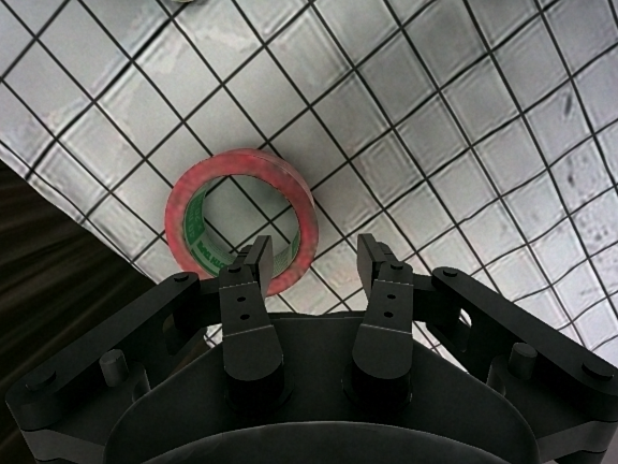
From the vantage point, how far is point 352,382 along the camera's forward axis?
6.2 cm

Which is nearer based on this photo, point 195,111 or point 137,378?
point 137,378

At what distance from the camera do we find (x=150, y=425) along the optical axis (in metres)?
0.06

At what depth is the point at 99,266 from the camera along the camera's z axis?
0.41 m

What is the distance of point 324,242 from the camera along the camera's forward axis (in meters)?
0.24

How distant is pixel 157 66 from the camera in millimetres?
202

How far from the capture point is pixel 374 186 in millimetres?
228

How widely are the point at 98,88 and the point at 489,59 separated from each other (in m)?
0.27

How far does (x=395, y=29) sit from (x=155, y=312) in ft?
0.71

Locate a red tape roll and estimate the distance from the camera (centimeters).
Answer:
(196,244), 21.5 centimeters

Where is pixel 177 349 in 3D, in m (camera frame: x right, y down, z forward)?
(-0.046, 0.041, 0.102)

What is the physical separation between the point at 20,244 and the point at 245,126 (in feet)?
1.03

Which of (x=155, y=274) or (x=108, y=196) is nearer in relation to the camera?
(x=108, y=196)

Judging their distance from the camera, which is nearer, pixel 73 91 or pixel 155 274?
pixel 73 91

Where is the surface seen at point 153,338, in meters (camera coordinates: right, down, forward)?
(-0.047, 0.032, 0.089)

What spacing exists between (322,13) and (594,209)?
0.26 m

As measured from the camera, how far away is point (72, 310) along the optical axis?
34.7cm

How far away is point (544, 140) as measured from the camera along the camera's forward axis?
21.4 centimetres
